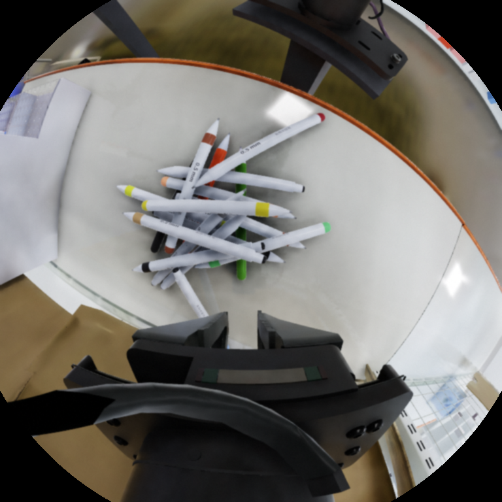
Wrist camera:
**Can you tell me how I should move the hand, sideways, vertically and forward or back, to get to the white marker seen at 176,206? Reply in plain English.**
To get to the white marker seen at 176,206: 0.053 meters to the left, 0.079 meters up and 0.027 meters forward.

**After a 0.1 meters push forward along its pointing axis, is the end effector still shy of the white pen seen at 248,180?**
No

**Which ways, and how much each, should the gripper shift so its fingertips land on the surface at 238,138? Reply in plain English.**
0.006 meters to the left, 0.144 meters up and 0.059 meters forward, relative to the hand.

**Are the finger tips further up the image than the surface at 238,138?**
No.

